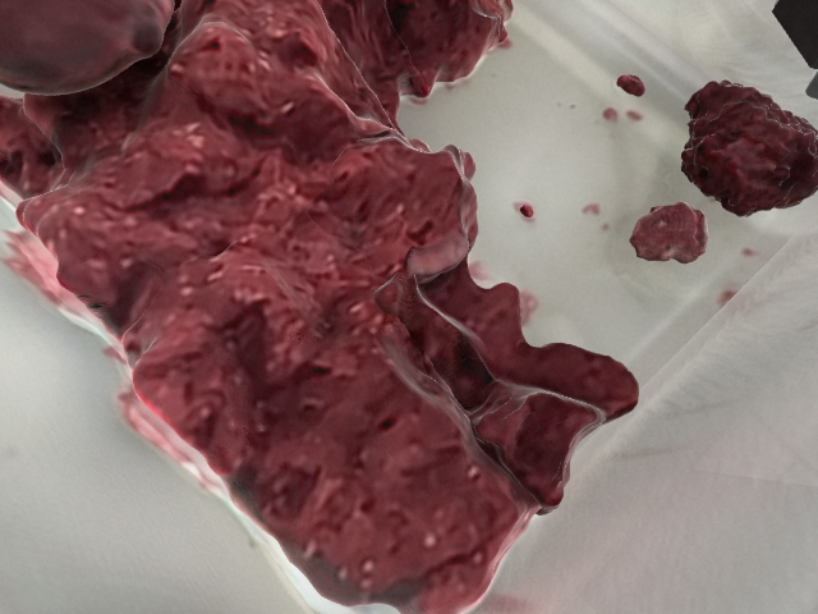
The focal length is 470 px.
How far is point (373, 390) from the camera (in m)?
0.173
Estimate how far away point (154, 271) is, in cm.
18.2
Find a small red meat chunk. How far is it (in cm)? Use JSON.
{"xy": [653, 236], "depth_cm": 23.4}
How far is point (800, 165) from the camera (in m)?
0.226
